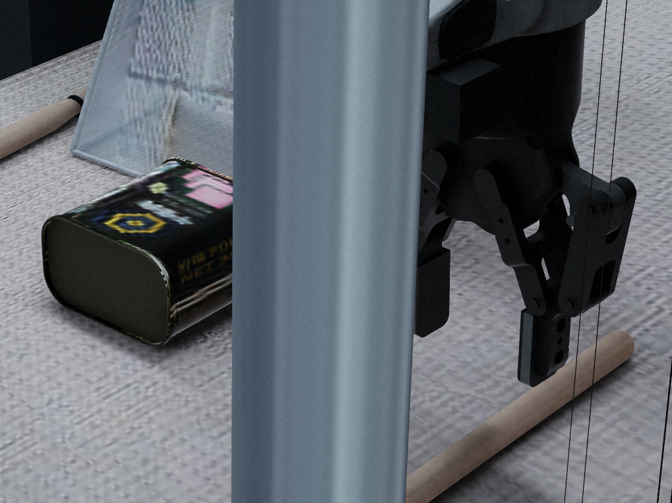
**Question:** Range to pixel (482, 238), in mm? Just the number.
**Answer:** 1240

**Question:** In terms of distance to the camera, which is greater: the wooden drumstick seen at (43, 123) or pixel (454, 50)?
**Answer:** wooden drumstick seen at (43, 123)

**Question:** Is pixel (2, 28) more in the foreground than pixel (186, 469)?
**Answer:** no

**Question:** distance from camera to pixel (482, 201), in mm? Just the number.
**Answer:** 974

**Question:** Estimate depth: pixel (459, 448). Answer in mm. Just the number.
**Answer:** 1035

**Question:** What's the distance to pixel (84, 496) from the camera position, in mm? Just the number.
**Answer:** 1026

